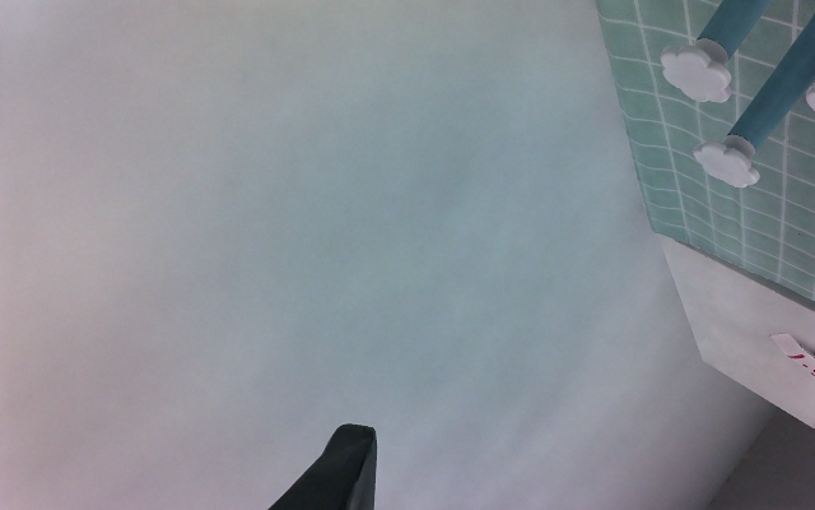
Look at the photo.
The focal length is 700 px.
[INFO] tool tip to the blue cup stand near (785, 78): 29 centimeters
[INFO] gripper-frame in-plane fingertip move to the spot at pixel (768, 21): right: 16 centimeters, then up: 8 centimeters
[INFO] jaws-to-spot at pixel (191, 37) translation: left: 16 centimeters, then up: 7 centimeters, then forward: 24 centimeters
